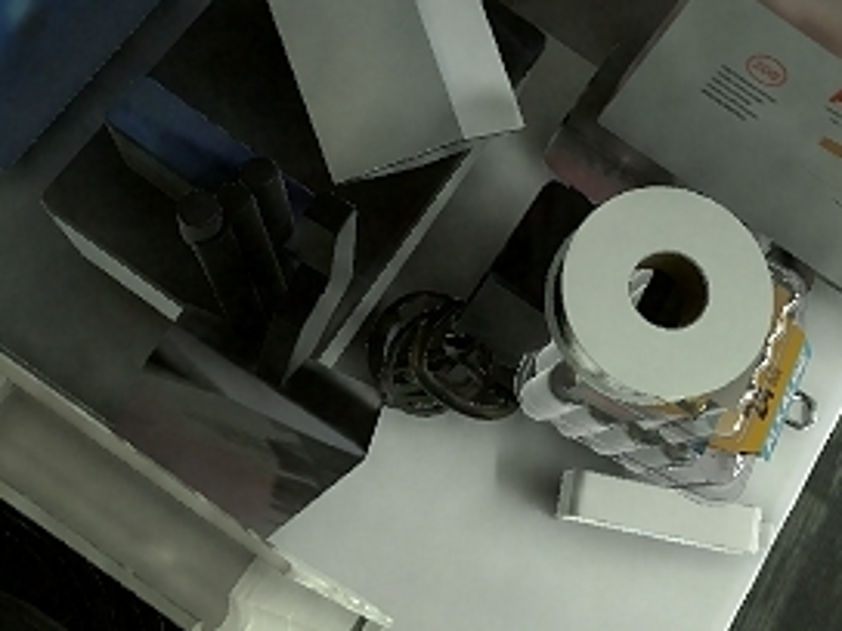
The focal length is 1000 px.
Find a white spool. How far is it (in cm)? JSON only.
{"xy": [707, 351], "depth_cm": 27.1}
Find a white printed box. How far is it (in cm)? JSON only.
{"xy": [772, 94], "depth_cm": 29.9}
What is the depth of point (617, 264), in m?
0.27
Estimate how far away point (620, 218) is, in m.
0.28
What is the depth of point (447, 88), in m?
0.25
